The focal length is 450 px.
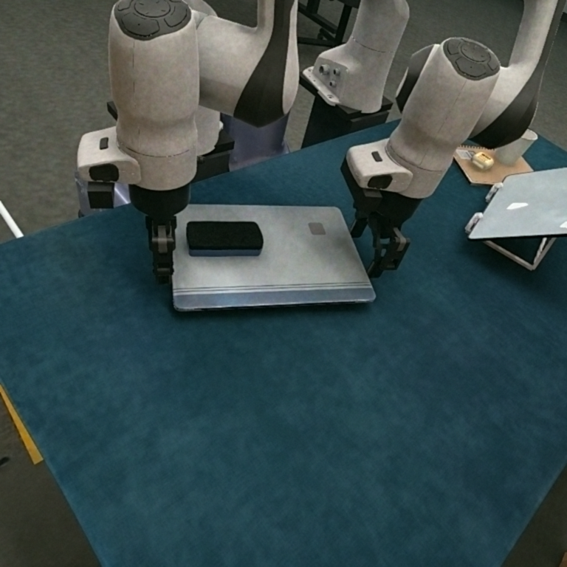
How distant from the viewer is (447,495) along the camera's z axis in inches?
21.33

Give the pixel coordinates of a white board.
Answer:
(534,205)

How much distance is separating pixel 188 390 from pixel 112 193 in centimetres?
25.2

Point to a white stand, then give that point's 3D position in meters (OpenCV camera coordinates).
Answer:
(512,257), at (0.442, -0.051, 0.866)

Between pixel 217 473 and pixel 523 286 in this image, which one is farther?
pixel 523 286

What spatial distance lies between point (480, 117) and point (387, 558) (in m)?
0.544

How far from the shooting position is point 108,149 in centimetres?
49.4

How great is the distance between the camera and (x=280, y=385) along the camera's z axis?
1.931 ft

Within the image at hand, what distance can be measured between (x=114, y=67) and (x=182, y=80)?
0.208 feet

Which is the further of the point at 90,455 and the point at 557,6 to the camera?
the point at 557,6

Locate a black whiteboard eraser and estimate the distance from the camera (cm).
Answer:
(207, 232), 66.6 cm

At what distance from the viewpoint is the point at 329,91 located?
111.9 centimetres

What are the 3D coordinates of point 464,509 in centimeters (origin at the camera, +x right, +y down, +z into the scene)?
(21.6, 26.9, 53.4)

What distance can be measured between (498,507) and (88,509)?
0.470m

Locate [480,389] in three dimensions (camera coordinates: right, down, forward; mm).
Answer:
(288, 154, 654)

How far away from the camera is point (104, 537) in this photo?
1.447ft

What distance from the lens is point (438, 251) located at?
83.7cm

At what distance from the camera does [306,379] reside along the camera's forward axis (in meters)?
0.602

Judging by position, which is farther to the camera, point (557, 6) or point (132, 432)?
point (557, 6)

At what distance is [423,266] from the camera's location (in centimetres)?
80.2
